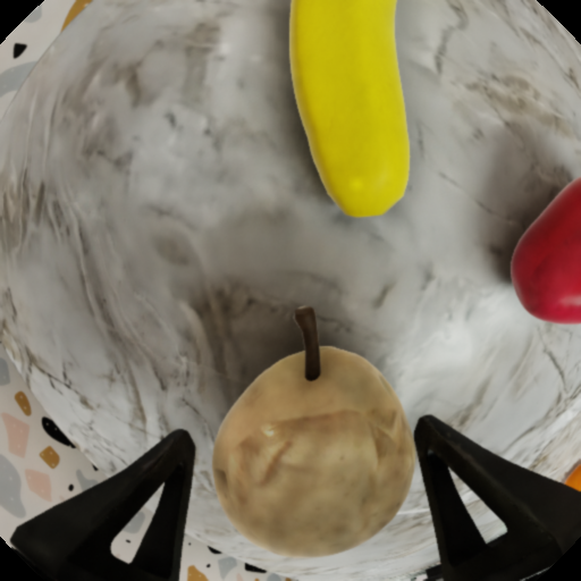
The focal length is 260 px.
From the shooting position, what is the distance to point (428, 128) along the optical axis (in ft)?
0.229

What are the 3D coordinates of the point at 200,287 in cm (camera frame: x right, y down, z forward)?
(-3.3, -0.1, 9.1)

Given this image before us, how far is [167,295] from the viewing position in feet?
0.306

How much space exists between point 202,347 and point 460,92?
0.466ft

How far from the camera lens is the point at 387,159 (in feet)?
0.176

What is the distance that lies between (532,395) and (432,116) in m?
0.155

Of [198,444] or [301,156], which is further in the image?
[198,444]

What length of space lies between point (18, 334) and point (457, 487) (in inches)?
13.01

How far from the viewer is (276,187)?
0.262 feet

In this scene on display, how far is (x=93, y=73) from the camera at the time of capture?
6.6 cm

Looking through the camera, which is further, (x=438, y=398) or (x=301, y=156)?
(x=438, y=398)

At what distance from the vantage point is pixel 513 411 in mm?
100

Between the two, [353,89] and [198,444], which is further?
[198,444]

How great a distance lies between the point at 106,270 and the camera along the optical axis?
0.303 feet

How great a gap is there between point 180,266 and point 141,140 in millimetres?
52

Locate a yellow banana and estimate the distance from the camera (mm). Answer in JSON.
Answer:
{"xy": [340, 143], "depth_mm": 55}

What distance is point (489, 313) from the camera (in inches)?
3.40

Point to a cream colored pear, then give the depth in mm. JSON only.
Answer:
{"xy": [342, 437], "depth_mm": 52}

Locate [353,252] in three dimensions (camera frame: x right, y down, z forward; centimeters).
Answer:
(2.1, -1.3, 8.4)
